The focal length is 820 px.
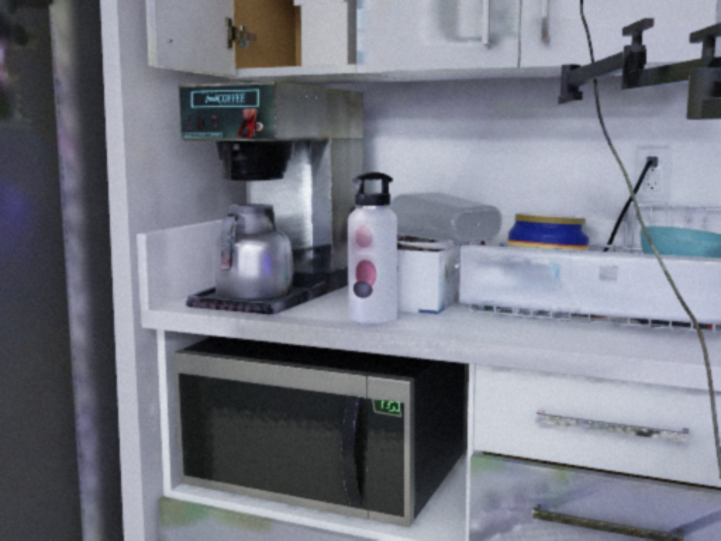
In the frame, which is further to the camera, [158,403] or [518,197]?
[518,197]

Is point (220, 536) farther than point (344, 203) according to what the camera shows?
No

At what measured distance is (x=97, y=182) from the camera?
1721mm

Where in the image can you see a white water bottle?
[365, 223]

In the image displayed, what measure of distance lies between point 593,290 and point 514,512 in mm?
408

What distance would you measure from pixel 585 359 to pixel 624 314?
7.40 inches

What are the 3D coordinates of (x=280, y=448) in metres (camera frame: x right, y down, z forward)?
(-0.157, 0.352, 1.610)

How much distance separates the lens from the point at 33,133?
1.55 meters

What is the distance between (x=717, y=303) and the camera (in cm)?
136.9

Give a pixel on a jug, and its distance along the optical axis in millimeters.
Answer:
(262, 261), 1616 millimeters

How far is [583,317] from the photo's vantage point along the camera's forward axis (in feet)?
5.06

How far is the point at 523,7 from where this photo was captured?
5.069ft

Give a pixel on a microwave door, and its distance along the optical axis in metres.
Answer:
(249, 406), 1.621 metres

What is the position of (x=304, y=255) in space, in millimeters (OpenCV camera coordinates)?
(-121, -32, 1772)

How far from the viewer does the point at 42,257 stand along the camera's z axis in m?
1.59

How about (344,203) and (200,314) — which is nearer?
(200,314)

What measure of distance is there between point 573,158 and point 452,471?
76.0 centimetres

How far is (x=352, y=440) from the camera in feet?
4.95

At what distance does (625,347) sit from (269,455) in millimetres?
723

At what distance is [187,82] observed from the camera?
1723mm
